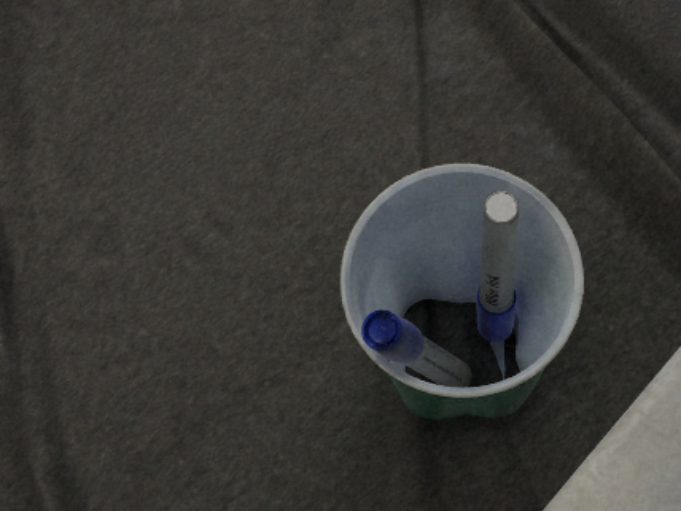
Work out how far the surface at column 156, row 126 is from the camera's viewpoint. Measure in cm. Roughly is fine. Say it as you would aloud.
One hundred twenty-four centimetres

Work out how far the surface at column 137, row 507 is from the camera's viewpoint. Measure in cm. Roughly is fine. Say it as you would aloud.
One hundred nineteen centimetres

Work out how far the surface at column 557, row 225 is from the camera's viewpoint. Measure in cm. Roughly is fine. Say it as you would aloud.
One hundred ten centimetres

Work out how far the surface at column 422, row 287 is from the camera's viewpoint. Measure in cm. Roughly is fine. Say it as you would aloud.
One hundred twenty centimetres

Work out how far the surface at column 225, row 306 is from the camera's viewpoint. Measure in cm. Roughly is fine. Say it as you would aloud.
One hundred twenty-two centimetres

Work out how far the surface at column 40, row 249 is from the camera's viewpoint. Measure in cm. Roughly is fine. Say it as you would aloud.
One hundred twenty-three centimetres

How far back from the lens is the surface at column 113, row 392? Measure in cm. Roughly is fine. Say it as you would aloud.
One hundred twenty-one centimetres

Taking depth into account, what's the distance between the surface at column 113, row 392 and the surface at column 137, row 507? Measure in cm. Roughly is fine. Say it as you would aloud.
Five centimetres

